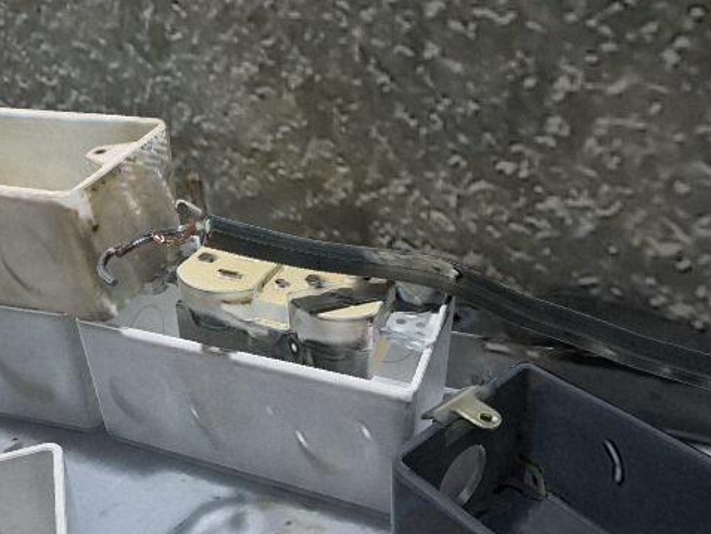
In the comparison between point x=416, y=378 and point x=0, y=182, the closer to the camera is point x=416, y=378.
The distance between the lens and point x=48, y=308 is 8 inches.
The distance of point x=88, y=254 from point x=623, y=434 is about 6 inches.
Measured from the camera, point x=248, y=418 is 8 inches away.
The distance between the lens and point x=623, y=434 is 7 inches.
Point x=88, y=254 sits 7 inches from the camera.
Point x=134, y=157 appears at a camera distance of 8 inches.
